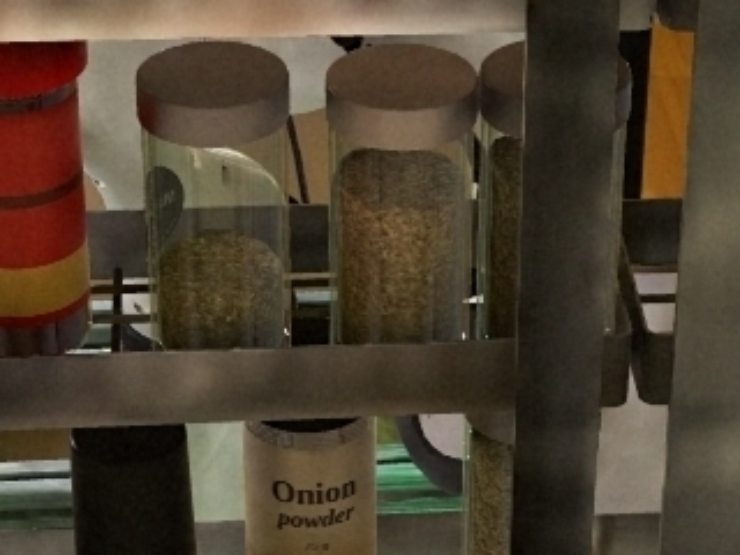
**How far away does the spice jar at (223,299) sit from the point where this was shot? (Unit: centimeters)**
It's about 72.9 centimeters away.

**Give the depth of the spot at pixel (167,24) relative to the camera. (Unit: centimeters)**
That's 67.3 centimeters.

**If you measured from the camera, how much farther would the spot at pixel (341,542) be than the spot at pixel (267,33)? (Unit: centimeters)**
It's 13.7 centimeters deeper.

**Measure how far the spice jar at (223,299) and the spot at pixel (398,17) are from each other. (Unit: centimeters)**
approx 10.5 centimeters

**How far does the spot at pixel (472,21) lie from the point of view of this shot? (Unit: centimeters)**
Approximately 67.8 centimeters.

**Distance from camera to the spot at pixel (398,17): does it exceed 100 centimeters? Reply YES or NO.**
NO

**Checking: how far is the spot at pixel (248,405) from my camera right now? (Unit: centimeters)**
Depth: 74.0 centimeters.

